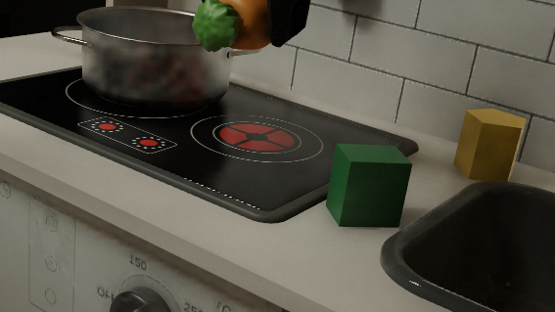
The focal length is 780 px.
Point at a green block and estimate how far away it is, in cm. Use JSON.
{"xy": [367, 178], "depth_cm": 41.6}
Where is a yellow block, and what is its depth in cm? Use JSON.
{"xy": [482, 147], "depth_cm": 50.5}
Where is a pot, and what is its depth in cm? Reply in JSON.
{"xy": [125, 65], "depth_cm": 53.9}
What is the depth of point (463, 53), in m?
0.561
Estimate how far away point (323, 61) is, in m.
0.633
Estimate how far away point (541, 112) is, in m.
0.538
